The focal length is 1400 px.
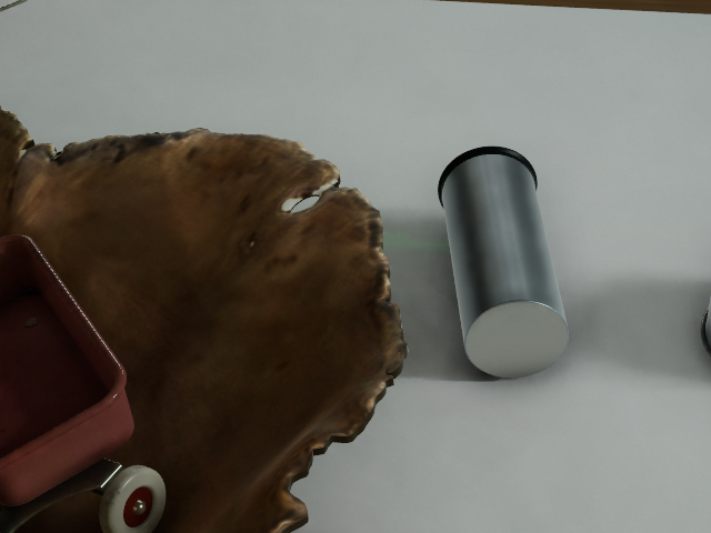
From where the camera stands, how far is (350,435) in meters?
0.36

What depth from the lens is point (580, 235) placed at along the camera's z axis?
0.50 m

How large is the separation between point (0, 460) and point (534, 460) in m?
0.16

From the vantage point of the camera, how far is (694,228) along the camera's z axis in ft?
1.63

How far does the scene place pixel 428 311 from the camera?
0.48 meters

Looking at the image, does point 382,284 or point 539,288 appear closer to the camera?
point 382,284

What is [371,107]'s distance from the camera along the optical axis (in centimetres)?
58.2

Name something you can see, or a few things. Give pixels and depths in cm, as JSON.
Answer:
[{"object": "silver cylinder", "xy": [499, 243], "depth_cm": 44.8}]

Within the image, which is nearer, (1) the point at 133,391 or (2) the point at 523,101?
(1) the point at 133,391

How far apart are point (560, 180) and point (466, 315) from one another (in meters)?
0.11

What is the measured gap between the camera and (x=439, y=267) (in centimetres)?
49.5

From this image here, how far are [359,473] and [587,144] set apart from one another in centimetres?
18.7

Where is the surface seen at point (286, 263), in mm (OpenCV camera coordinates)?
(-21, -1, 431)

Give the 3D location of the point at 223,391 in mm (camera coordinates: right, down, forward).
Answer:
(-39, 37, 419)

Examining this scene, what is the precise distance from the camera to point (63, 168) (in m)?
0.48

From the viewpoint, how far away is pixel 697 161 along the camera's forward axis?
1.733 feet

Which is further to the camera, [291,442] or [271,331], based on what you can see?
[271,331]

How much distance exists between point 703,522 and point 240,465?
0.428ft
